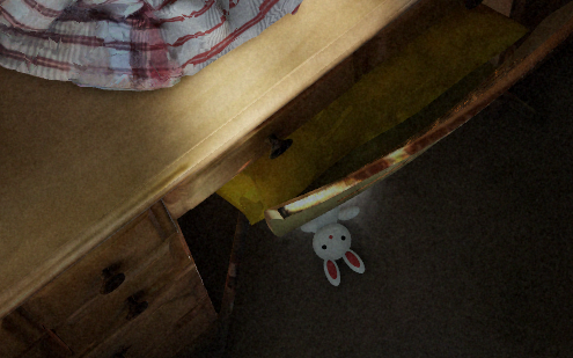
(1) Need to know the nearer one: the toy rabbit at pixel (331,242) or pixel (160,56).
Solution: pixel (160,56)
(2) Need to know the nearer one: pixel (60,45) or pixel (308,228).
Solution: pixel (60,45)
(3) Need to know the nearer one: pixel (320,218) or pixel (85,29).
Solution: pixel (85,29)
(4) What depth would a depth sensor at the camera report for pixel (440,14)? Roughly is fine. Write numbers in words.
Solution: one hundred fifty-two centimetres
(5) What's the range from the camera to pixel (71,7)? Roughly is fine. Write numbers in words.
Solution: one hundred thirty-eight centimetres
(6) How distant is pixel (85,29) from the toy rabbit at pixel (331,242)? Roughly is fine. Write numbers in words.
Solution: seventy-five centimetres
